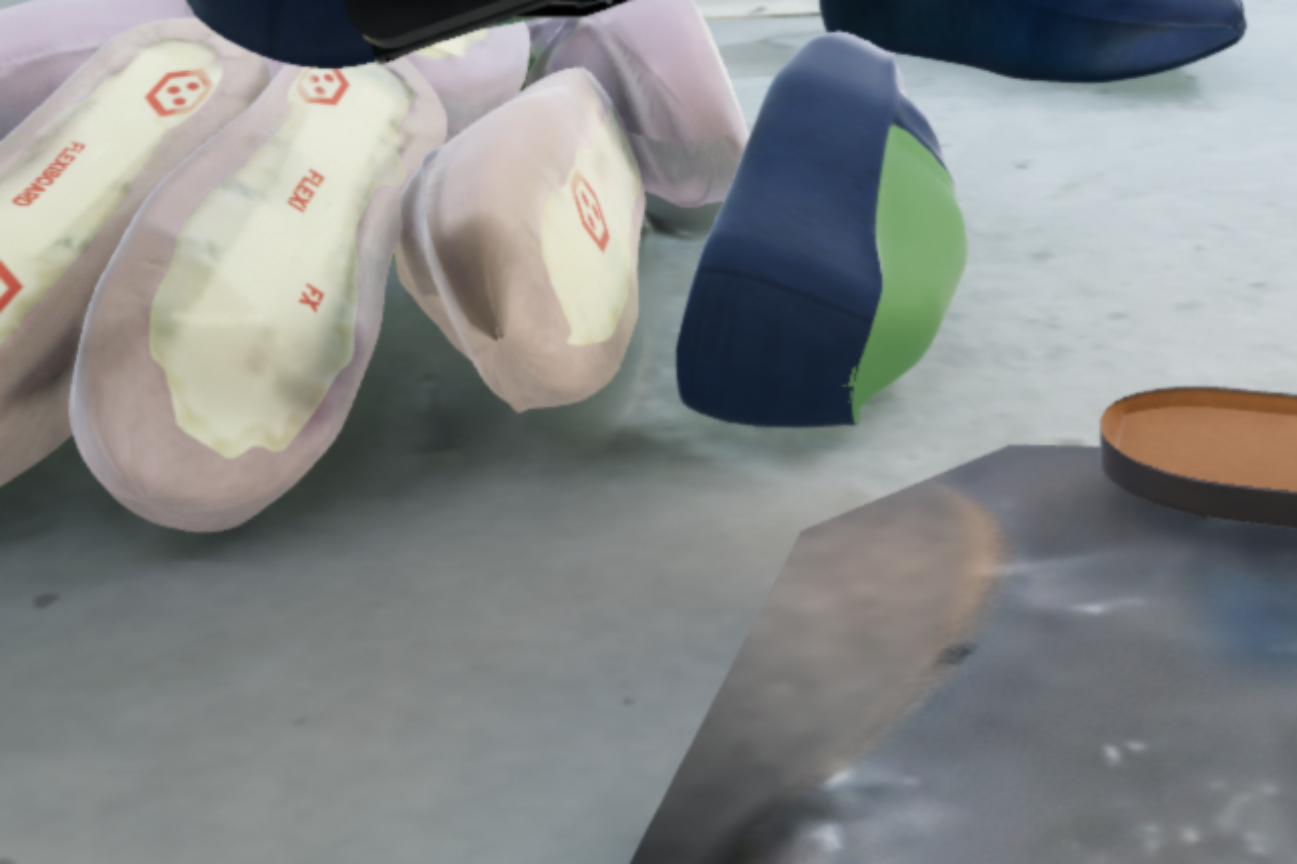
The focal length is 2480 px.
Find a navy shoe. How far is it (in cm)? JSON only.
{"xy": [788, 260], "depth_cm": 78.3}
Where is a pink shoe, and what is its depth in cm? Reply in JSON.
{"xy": [226, 403], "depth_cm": 75.7}
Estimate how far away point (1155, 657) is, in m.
0.514
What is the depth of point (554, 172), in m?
0.830
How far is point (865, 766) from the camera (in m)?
0.483
